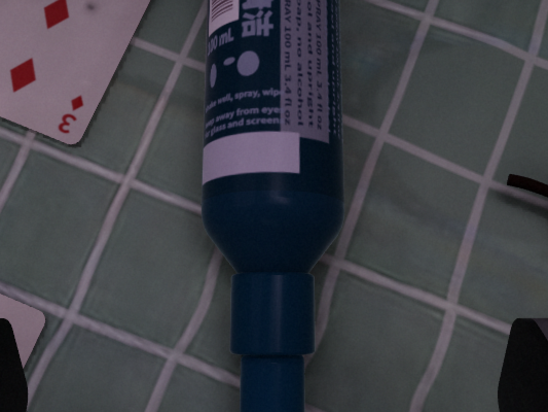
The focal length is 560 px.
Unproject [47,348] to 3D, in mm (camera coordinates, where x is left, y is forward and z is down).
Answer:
(73, 182, 46)

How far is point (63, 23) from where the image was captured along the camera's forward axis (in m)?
0.202

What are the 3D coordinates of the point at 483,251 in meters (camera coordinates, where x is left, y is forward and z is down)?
(-0.070, 0.185, 0.015)

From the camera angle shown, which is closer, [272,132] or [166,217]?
[272,132]

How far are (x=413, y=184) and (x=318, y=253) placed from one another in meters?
0.053

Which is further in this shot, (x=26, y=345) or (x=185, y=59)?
(x=185, y=59)

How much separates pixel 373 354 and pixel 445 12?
0.124 metres

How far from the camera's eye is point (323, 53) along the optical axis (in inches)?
6.27

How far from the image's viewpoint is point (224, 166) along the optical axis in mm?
151

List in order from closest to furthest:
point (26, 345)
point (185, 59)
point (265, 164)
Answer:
point (265, 164) → point (26, 345) → point (185, 59)

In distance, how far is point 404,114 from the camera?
7.69 inches

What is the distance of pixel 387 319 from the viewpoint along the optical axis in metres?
0.181

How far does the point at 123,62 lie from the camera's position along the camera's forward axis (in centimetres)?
20.2

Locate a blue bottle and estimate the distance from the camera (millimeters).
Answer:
(280, 82), 152 millimeters

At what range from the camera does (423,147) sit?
19.3 cm

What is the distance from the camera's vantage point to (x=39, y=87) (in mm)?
197

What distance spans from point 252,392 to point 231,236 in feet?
0.137

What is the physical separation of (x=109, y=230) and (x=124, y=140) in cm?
3.2
